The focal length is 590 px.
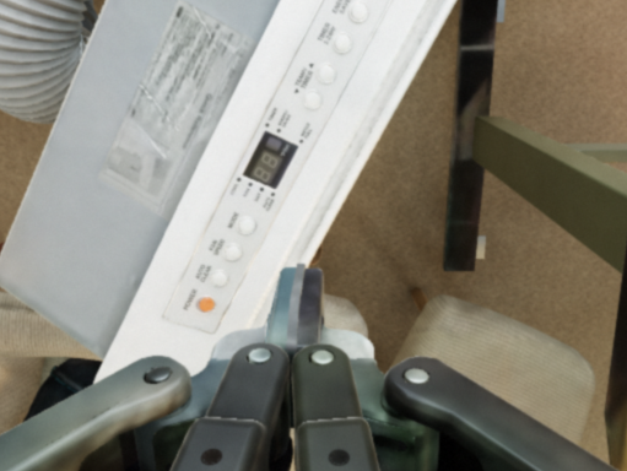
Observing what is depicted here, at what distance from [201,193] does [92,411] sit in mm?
364

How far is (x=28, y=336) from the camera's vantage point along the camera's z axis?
29.94 inches

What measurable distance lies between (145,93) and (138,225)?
0.106m

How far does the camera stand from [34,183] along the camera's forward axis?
504mm

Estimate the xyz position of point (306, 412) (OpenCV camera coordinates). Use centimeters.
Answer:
(-0.1, 3.0, 10.6)

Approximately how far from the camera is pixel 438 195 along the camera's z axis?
135.2cm

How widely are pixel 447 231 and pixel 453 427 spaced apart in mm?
1205

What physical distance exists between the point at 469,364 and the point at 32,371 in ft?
2.315

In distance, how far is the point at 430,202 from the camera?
135.7 centimetres

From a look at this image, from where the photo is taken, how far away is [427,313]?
107.2 centimetres

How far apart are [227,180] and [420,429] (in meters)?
0.368

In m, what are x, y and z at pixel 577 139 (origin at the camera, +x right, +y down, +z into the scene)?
(0.602, -0.222, 1.323)

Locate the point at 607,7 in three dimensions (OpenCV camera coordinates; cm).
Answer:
(63.4, -49.1, 122.6)

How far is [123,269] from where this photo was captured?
1.644 ft

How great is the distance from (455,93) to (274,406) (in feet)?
3.788

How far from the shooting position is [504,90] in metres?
1.276

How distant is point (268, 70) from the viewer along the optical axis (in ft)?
1.414

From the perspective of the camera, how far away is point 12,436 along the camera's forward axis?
0.335ft
